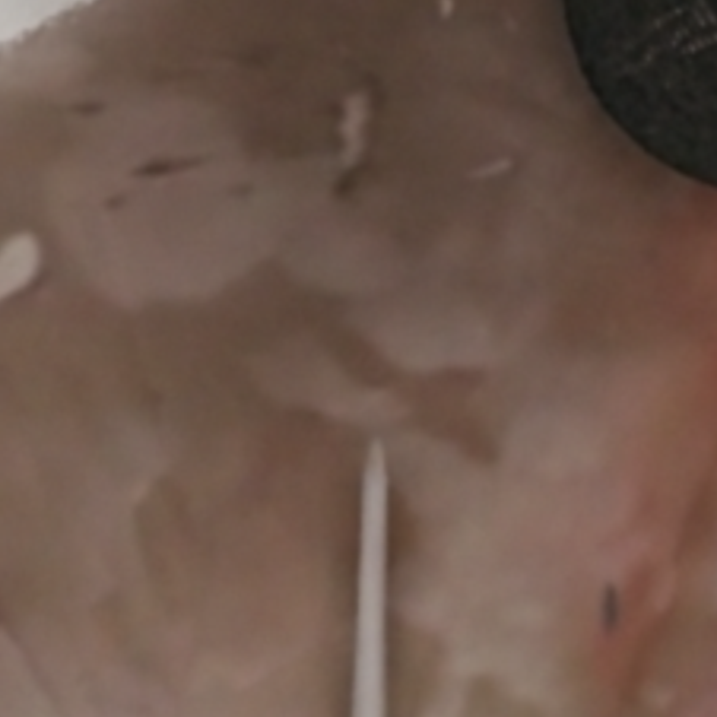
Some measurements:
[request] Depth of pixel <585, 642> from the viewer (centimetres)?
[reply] around 21.6cm
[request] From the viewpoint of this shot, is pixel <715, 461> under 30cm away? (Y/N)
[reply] Y
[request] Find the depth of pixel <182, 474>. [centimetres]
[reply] around 21.5cm
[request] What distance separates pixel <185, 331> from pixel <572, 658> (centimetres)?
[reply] around 9.2cm
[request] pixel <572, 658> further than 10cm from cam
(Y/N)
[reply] Y
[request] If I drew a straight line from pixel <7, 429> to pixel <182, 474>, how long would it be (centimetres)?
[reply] around 3.3cm
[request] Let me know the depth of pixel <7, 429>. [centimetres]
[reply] around 21.4cm
